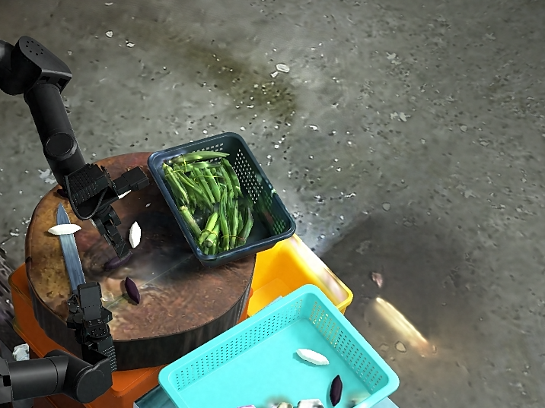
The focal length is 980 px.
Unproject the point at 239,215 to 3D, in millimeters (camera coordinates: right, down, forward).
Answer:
(-83, 28, 2456)

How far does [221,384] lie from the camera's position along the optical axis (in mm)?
2097

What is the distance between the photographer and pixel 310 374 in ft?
7.031

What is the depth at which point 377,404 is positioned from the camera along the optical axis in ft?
6.969

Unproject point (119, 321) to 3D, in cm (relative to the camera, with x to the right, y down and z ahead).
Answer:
(-34.9, 26.8, 223.8)

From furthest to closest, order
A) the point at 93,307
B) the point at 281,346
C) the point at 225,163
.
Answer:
the point at 225,163
the point at 281,346
the point at 93,307

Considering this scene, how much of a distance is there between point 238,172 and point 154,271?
0.372 m

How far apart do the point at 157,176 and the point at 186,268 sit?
238 millimetres

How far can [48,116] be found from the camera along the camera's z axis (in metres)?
2.156

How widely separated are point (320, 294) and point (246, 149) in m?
0.497

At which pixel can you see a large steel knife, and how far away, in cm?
(73,273), 229.5 cm

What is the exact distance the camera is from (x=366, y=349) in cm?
210.6

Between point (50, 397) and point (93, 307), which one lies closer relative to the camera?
point (93, 307)

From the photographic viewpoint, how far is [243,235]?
235.6 centimetres

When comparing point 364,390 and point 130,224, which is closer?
point 364,390

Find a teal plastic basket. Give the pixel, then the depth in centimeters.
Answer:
(270,362), 214.8 centimeters

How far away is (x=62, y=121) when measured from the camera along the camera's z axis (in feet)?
7.078

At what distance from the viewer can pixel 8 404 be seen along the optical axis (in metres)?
2.654

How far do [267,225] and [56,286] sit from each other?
0.537 meters
